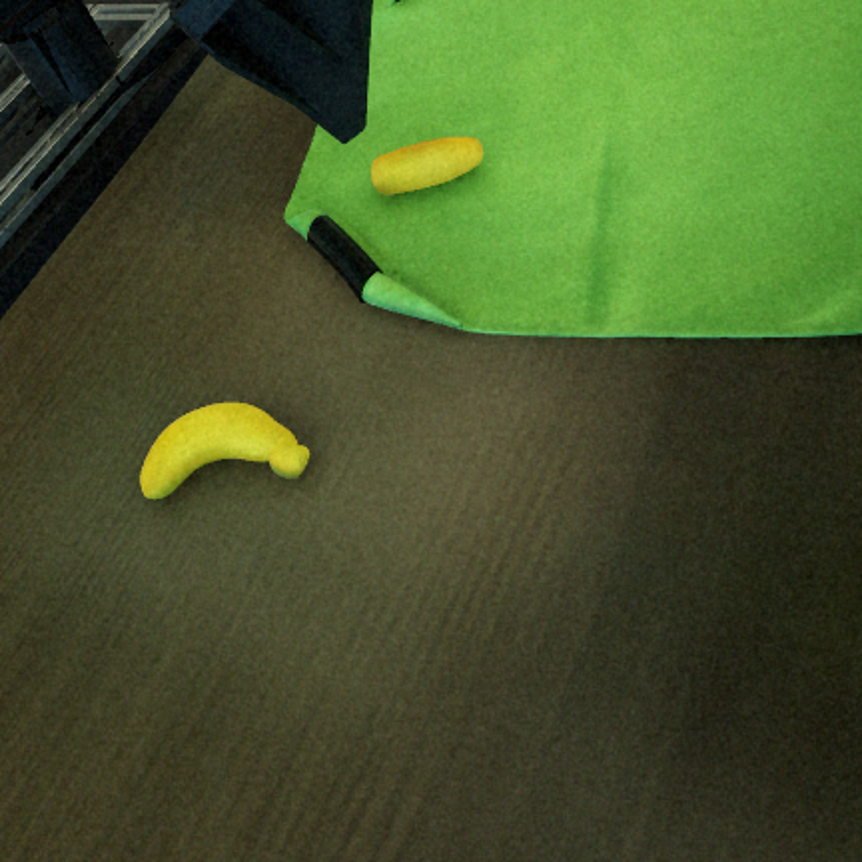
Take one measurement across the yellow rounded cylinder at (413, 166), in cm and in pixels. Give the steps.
Physical span ≈ 4.9 cm
Endpoints: (371, 177), (482, 149)
Span in the image = √((482 - 371)² + (177 - 149)²) = 114 px
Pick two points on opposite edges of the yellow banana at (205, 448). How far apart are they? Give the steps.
Physical span ≈ 5.8 cm
Endpoints: (146, 457), (293, 435)
Span in the image = √((293 - 146)² + (457 - 435)²) = 149 px
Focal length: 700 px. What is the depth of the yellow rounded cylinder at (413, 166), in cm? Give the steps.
Depth = focal length × physical span / span in the image = 700 × 4.9 / 114 = 30.1 cm
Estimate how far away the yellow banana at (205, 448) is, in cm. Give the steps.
Depth = focal length × physical span / span in the image = 700 × 5.8 / 149 = 27.2 cm
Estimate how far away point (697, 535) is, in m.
0.213
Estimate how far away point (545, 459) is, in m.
0.240
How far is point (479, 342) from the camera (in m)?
0.272
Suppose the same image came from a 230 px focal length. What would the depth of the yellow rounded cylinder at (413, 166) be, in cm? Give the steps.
Depth = focal length × physical span / span in the image = 230 × 4.9 / 114 = 9.9 cm
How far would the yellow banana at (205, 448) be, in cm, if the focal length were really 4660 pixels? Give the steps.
Depth = focal length × physical span / span in the image = 4660 × 5.8 / 149 = 181.4 cm
